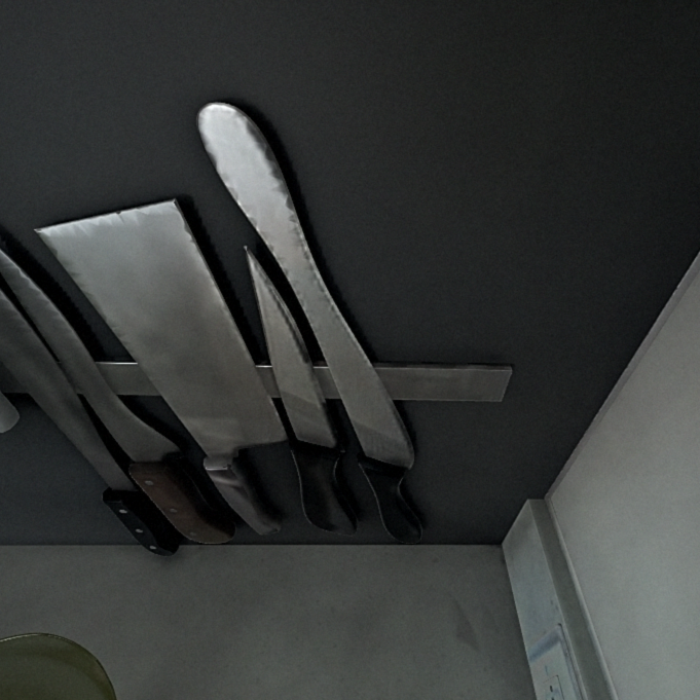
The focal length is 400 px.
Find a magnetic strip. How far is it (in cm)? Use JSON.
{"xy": [485, 384], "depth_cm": 25.8}
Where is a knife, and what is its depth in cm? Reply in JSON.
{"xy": [287, 362], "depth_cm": 23.8}
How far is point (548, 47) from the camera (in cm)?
14.5
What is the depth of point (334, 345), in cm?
23.0
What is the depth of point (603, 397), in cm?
28.0
